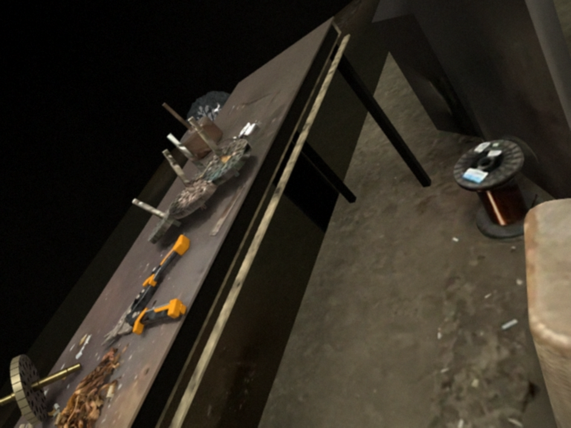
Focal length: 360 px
Is the flat metal blade at pixel [237, 193] more than 30 centimeters from where the picture was taken? -> Yes
Of the slotted metal disc at pixel [187, 200] and pixel [230, 104], which sits deeper in the scene? -> Pixel [230, 104]
Please compare the grey slotted stator disc at pixel [33, 403] and pixel [390, 123] and say which is nearer to the camera. -> The grey slotted stator disc at pixel [33, 403]
Is the gap between the camera and pixel [213, 264] smaller than 40 centimeters? -> No
